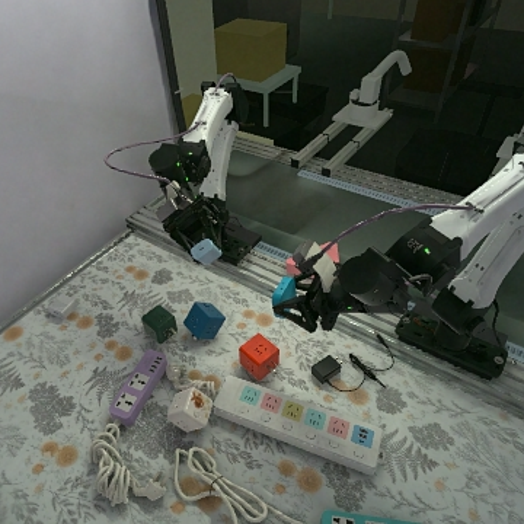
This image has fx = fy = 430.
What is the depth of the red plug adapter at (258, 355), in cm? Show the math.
Real span ≈ 7.6 cm
Edge pixels: (244, 343), (273, 369)
Span in pixels = √((273 - 244)² + (369 - 343)²) = 39 px
Depth = focal length × real span / span in pixels = 430 × 7.6 / 39 = 83.8 cm
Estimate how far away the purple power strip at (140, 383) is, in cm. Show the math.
Real span ≈ 17.0 cm
Edge pixels: (115, 424), (160, 352)
Span in pixels = √((160 - 115)² + (424 - 352)²) = 85 px
Depth = focal length × real span / span in pixels = 430 × 17.0 / 85 = 86.0 cm
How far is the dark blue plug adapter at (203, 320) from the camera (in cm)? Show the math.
Real span ≈ 8.8 cm
Edge pixels: (193, 339), (212, 305)
Span in pixels = √((212 - 193)² + (339 - 305)²) = 39 px
Depth = focal length × real span / span in pixels = 430 × 8.8 / 39 = 97.0 cm
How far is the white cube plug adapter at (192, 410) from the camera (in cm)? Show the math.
Real span ≈ 8.0 cm
Edge pixels: (173, 398), (208, 421)
Span in pixels = √((208 - 173)² + (421 - 398)²) = 42 px
Depth = focal length × real span / span in pixels = 430 × 8.0 / 42 = 81.9 cm
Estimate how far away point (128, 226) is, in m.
1.359
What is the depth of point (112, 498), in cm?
73.0
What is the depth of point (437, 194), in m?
1.296
